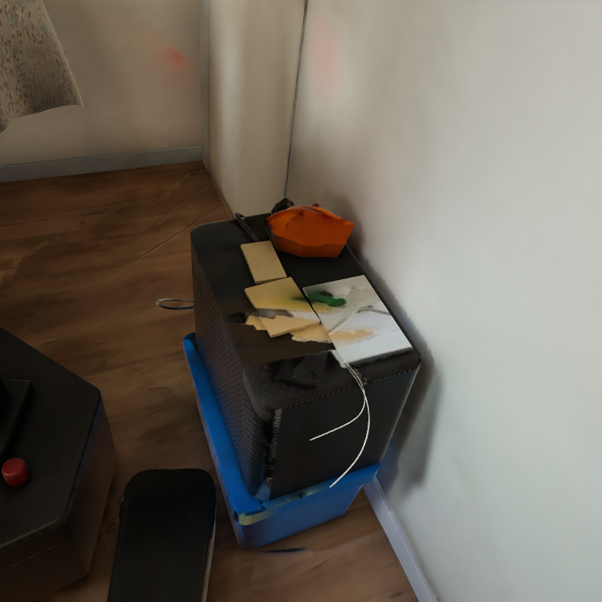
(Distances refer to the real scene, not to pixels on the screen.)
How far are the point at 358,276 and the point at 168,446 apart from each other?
25.81 inches

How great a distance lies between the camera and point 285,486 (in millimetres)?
1033

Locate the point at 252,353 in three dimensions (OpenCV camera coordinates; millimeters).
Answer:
(-77, 84, 897)

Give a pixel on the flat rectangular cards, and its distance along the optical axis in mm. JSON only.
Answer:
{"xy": [270, 306], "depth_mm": 962}

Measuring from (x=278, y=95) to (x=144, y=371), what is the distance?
78.4 cm

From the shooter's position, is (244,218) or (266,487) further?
(244,218)

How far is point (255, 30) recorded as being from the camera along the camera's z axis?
1405 mm

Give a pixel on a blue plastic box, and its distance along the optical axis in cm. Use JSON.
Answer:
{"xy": [264, 518], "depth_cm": 105.7}

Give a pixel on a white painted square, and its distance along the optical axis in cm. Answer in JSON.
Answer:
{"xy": [352, 324], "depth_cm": 95.6}

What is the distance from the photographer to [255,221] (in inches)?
44.61

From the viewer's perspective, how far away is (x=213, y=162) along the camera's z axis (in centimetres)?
206.0

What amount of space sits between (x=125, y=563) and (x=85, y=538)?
9.4 centimetres

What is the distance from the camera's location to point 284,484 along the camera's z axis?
1.02 m

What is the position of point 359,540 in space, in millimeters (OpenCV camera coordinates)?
(128, 526, 1240)

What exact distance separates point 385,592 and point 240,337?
0.66 m

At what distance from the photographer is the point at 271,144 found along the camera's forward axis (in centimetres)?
146.3

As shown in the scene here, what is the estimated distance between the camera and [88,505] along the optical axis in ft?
3.53

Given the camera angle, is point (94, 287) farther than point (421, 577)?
Yes

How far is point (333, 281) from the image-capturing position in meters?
1.04

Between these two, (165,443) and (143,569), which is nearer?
(143,569)
